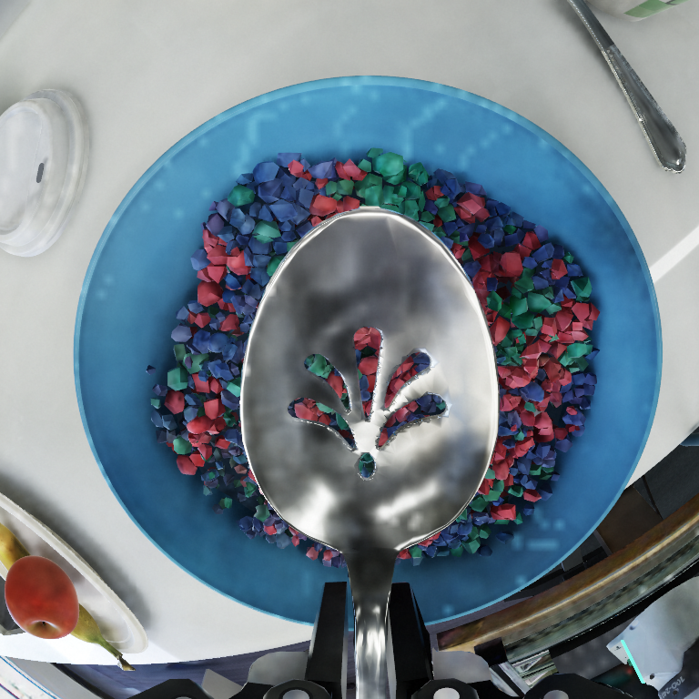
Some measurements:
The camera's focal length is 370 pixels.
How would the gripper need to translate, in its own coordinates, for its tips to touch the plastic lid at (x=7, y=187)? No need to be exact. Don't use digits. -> Left eighteen centimetres, up fifteen centimetres, forward three centimetres.
